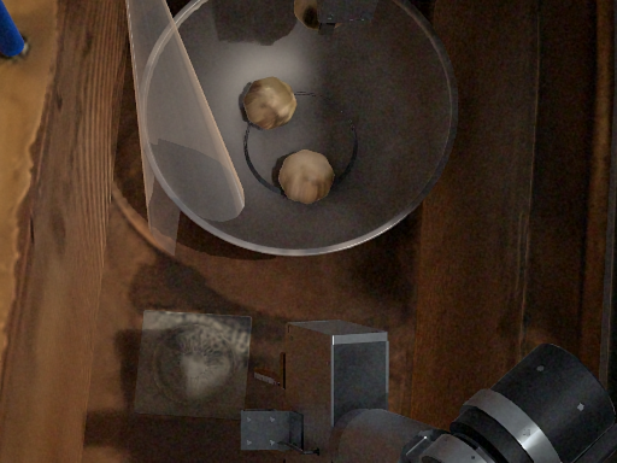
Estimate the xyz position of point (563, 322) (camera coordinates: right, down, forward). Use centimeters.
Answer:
(19.4, 6.9, 133.4)

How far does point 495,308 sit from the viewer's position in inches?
54.99

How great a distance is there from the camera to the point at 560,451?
40.37 inches

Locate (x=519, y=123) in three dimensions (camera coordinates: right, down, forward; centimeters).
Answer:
(17.2, -8.8, 142.5)

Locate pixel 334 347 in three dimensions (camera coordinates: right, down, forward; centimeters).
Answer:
(1.7, 7.6, 114.9)

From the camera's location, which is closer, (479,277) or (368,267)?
(479,277)

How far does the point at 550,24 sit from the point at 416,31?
0.599 feet

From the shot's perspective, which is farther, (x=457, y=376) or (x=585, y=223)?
(x=457, y=376)

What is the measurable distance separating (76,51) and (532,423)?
620 millimetres

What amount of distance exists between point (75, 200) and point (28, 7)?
0.559 ft

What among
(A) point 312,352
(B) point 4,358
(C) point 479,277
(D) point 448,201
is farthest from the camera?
(D) point 448,201

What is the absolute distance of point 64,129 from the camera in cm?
145.0

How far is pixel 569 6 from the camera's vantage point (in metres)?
1.422

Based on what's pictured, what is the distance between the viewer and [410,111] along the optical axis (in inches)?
62.77

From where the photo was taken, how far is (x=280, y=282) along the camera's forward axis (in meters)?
1.581

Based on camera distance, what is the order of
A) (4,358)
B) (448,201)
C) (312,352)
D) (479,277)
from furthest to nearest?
(448,201)
(479,277)
(4,358)
(312,352)

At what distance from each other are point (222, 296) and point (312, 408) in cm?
41.3

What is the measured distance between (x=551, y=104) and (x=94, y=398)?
0.481 metres

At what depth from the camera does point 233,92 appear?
5.327 ft

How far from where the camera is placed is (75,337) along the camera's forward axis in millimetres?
1503

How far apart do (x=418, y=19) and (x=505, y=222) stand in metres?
0.238

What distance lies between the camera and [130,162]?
162.3 centimetres

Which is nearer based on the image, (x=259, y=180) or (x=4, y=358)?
(x=4, y=358)
